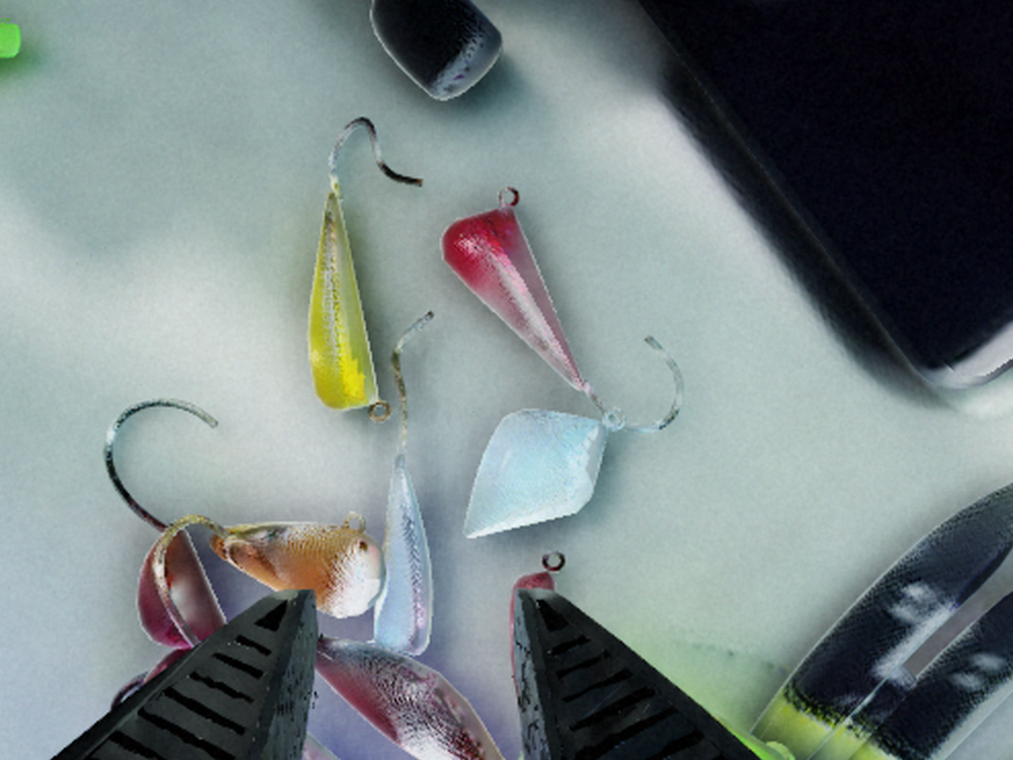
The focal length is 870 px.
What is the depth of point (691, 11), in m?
0.173
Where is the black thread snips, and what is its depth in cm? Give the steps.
Location: (872, 709)
Opposite edges: (882, 575), (1005, 698)
Apparent size = sqrt((1005 - 882)^2 + (698 - 575)^2) = 174 px
Physical size ≈ 3.1 cm
Depth = focal length * physical size / apparent size = 870 * 3.1 / 174 = 15.5 cm
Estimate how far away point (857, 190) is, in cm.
16.9
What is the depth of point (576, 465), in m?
0.156
